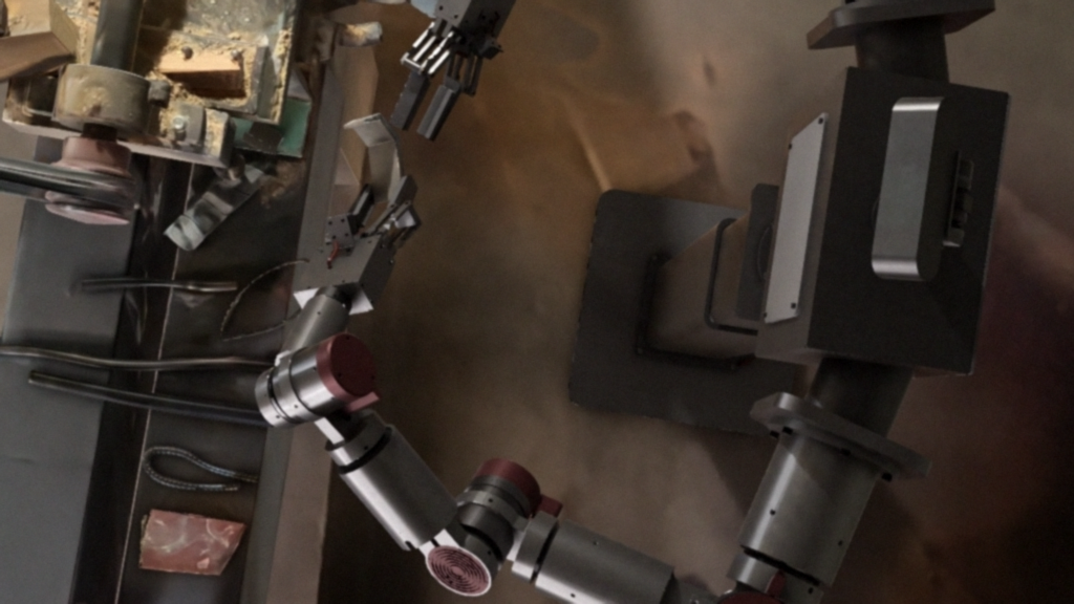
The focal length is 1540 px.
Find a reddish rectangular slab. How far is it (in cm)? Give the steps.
Pixel: (218, 542)
Endpoints: (141, 537), (235, 549)
Size in the image = sqrt((235 - 141)**2 + (549 - 537)**2) = 95 px
True size ~ 12.3 cm
Depth = focal length * true size / size in the image = 1540 * 12.3 / 95 = 199.4 cm
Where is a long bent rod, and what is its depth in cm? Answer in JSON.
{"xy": [207, 363], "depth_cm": 201.5}
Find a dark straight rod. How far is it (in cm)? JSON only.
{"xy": [180, 407], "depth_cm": 200.3}
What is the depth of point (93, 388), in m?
2.00
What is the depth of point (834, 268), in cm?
145.9
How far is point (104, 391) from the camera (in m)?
2.00
